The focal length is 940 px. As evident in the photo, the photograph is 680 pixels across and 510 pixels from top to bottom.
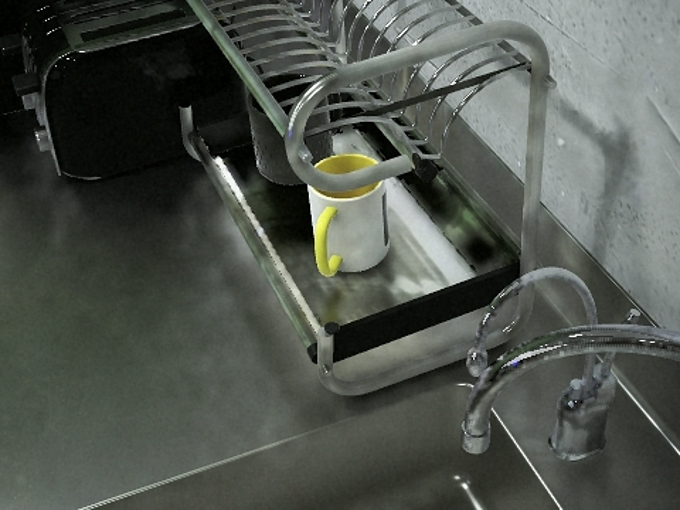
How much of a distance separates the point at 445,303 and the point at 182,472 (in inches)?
12.11

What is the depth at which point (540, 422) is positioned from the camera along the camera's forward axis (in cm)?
92.7

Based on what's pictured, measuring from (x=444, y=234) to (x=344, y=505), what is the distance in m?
0.320

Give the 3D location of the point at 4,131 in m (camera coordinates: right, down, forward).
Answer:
(-0.492, -0.182, 1.374)

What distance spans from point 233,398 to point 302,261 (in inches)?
7.06

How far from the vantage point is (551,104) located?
94.6cm

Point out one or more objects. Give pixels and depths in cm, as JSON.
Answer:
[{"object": "dish drainer", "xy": [388, 303], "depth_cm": 99.6}]

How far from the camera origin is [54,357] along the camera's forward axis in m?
1.023

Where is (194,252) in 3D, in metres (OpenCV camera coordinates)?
(-0.177, -0.003, 1.145)

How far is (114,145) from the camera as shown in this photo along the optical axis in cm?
124.2

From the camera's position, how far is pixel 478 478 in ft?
3.451

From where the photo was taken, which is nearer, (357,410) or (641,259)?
(641,259)

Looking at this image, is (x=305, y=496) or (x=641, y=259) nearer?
(x=641, y=259)

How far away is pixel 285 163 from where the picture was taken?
113.7 cm

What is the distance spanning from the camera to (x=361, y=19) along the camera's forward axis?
4.525 feet

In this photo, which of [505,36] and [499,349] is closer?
[505,36]

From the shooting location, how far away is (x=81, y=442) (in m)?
0.933

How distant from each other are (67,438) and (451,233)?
465 millimetres
